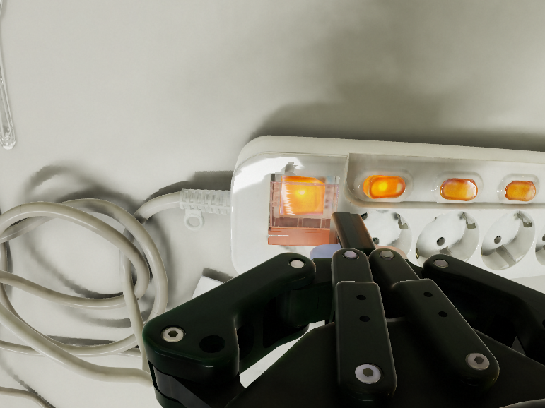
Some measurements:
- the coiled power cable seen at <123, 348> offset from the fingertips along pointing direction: 3 centimetres
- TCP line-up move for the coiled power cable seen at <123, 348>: 13 centimetres left; 11 centimetres down
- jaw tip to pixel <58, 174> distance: 18 centimetres
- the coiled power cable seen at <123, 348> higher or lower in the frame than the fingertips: lower
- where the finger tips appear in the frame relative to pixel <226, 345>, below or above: above
